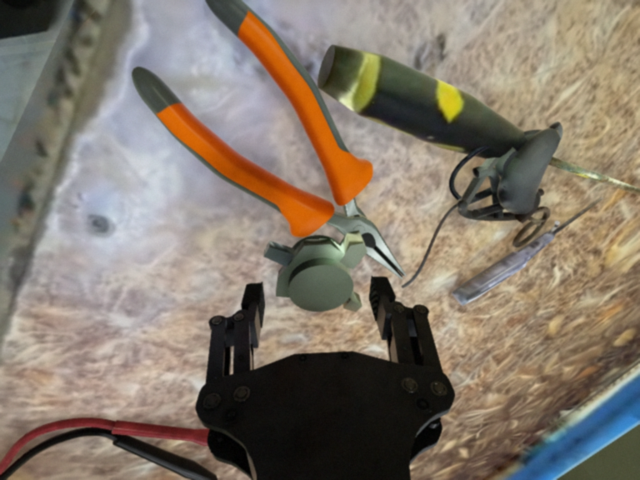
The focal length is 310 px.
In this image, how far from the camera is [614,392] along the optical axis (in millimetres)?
398

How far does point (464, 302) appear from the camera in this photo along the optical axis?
9.43 inches

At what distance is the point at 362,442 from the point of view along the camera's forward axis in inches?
3.78

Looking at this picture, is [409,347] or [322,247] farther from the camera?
[322,247]

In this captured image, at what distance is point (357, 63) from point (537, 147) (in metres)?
0.105

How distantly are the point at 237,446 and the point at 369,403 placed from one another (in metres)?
0.052

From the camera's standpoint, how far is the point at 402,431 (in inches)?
3.89

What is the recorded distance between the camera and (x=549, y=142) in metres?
0.162

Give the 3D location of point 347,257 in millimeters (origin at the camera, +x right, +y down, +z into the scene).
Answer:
(15, 9, 172)

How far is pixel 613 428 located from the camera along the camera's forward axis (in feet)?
1.267

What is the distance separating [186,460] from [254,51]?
325 mm

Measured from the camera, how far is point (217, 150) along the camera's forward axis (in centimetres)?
14.1

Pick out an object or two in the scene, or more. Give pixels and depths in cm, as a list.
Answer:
- black test probe [173, 460]: 26.9 cm
- translucent screwdriver [487, 280]: 23.5 cm

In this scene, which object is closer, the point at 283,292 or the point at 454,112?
the point at 454,112

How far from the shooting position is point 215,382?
0.113 metres

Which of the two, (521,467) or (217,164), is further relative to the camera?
(521,467)

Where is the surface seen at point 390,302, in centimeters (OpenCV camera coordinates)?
(3.6, 3.1, 15.8)

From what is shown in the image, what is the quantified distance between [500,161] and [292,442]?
6.65 inches
